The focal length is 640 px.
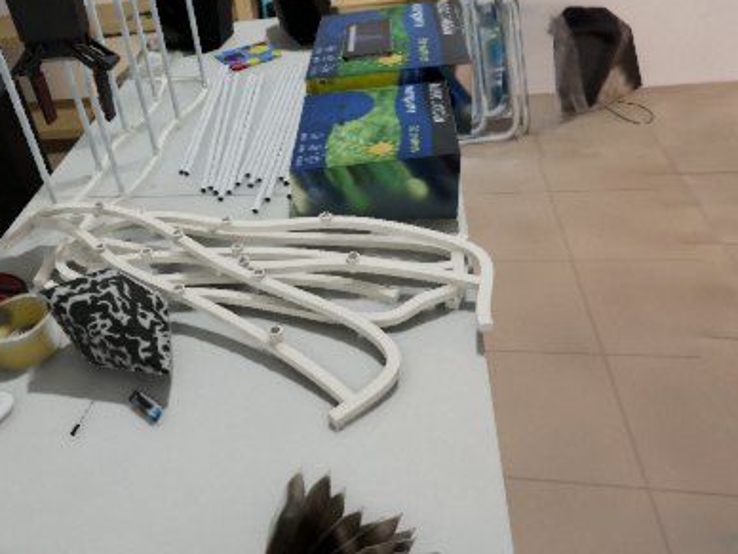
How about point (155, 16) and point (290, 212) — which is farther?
point (155, 16)

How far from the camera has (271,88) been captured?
1343 millimetres

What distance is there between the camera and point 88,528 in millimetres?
578

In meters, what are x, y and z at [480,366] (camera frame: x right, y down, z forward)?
(0.111, 0.094, 0.736)

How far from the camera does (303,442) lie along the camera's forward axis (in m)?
0.657

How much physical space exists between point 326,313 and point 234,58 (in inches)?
37.13

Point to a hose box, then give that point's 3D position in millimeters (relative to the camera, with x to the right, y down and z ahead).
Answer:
[375,138], at (3, -202, 939)

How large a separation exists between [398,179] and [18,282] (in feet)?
1.849

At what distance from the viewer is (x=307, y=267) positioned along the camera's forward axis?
81.0 centimetres

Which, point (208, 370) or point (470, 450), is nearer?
point (470, 450)

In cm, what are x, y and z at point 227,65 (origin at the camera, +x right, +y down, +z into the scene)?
(-33.2, -49.5, 143.7)

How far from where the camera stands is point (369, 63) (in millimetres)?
1095

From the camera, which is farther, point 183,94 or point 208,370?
point 183,94

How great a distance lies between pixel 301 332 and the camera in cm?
77.8

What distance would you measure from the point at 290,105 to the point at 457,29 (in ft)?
1.081

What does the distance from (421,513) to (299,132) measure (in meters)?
0.597

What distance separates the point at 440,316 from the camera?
0.795 meters

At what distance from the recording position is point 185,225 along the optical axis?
3.085 feet
